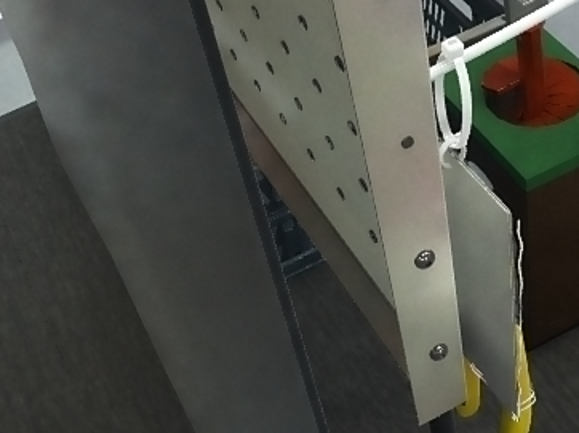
Is the pliers at (x=479, y=235) located more distant from the camera compared to the spot at (x=279, y=365)?
yep
Is the spot at (x=90, y=429) or is the spot at (x=535, y=240) the farther one from the camera?
the spot at (x=90, y=429)
Who is nearer to the camera, the spot at (x=272, y=355) or the spot at (x=128, y=307)?
the spot at (x=272, y=355)
